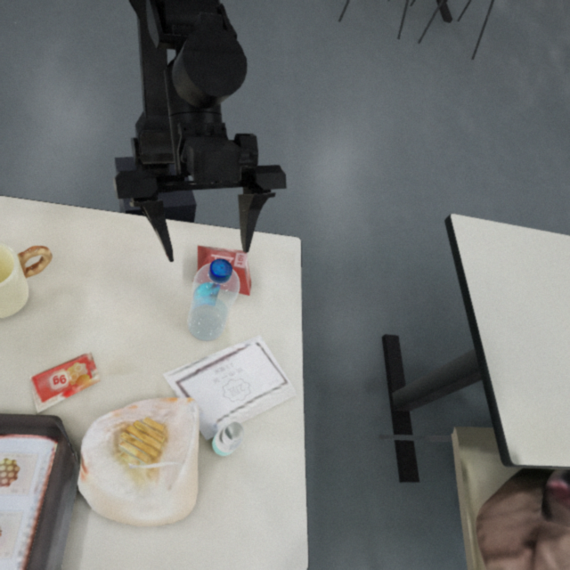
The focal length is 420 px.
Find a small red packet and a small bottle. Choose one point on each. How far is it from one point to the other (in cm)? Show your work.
Small red packet: at (47, 382), depth ≈ 62.7 cm
Small bottle: at (225, 450), depth ≈ 60.3 cm
Gap in the image plane ≈ 28.5 cm
Depth gap = 62.7 - 60.3 = 2.4 cm
Distance = √(gap in the image plane² + depth gap²) = √(28.5² + 2.4²) = 28.6 cm
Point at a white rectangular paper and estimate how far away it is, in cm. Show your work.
Pixel: (242, 372)
Opposite edges: (214, 353), (248, 419)
Size in pixels = √((248 - 214)² + (419 - 353)²) = 74 px
Real size ≈ 12.4 cm
Distance from the camera = focal length · real size / size in pixels = 420 · 12.4 / 74 = 70.4 cm
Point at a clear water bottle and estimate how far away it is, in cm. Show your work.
Pixel: (208, 324)
Opposite edges: (192, 298), (231, 308)
Size in pixels = √((231 - 192)² + (308 - 298)²) = 40 px
Real size ≈ 6.0 cm
Distance from the camera = focal length · real size / size in pixels = 420 · 6.0 / 40 = 63.0 cm
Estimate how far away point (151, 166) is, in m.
0.802
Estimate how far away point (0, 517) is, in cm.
54.0
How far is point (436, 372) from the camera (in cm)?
131.9
